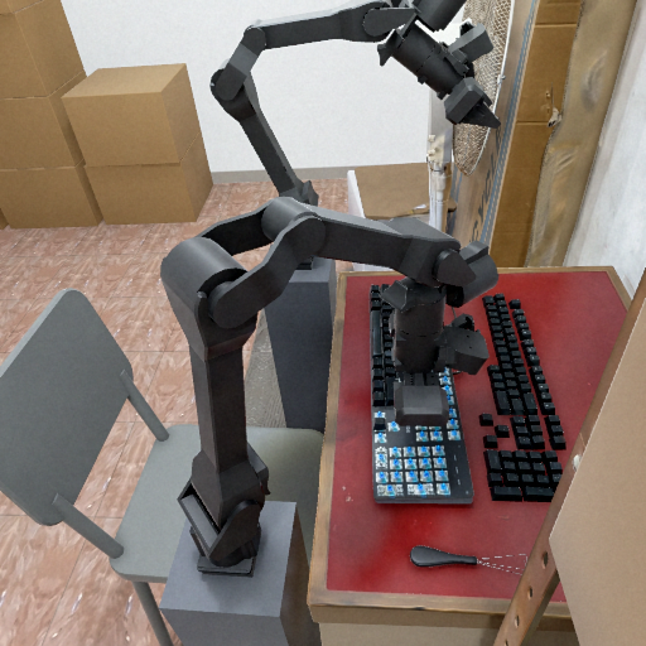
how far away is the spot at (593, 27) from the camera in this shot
966 mm.
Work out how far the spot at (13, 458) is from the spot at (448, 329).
657 mm.
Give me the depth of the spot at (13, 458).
794 mm.
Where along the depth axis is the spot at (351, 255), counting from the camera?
485 mm.
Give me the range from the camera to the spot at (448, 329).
666 mm.
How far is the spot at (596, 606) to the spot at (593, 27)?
1072 mm.
